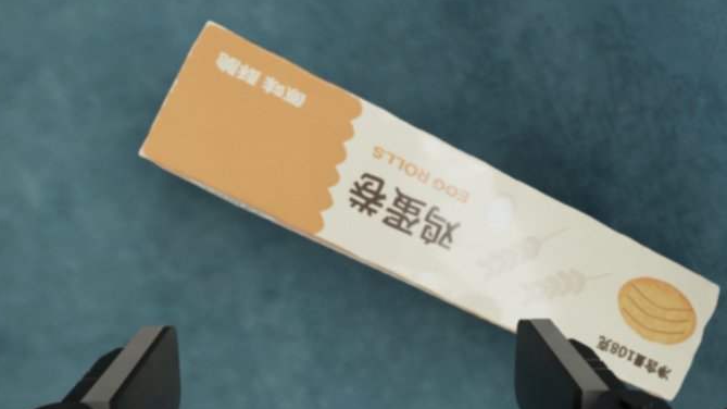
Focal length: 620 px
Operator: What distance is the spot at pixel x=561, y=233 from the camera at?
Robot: Approximately 237 millimetres.
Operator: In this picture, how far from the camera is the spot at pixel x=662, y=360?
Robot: Approximately 246 millimetres.
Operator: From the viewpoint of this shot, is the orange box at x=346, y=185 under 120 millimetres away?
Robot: No.
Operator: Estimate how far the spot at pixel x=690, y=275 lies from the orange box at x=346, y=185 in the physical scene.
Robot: Approximately 147 millimetres.
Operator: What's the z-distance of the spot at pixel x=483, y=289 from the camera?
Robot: Approximately 230 millimetres.
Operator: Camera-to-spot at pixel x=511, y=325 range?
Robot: Approximately 232 millimetres.
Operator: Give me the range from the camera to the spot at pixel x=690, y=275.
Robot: Approximately 249 millimetres.
